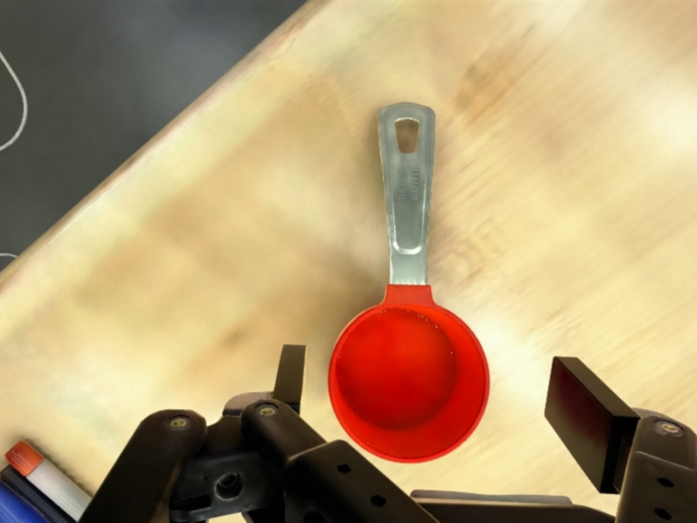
Query: The small red measuring cup near (413, 386) is how far from the spot at (70, 310)?
Result: 14.0 centimeters
Query: Given 29 centimeters, is the small red measuring cup near (413, 386) nearer the camera than that?
Result: yes
Query: i need the depth for the spot at (533, 188)
Result: 19.4 centimeters
Query: What's the z-distance of the spot at (70, 310) from the camera?
Result: 19.8 centimeters
Query: Roughly how far is the spot at (524, 229) from the spot at (49, 261) in the actual scene?
Result: 18.4 centimeters
Query: What's the z-distance of the spot at (334, 83) from the camera?
Result: 18.2 centimeters
Query: please estimate depth for the spot at (596, 125)
Result: 19.0 centimeters
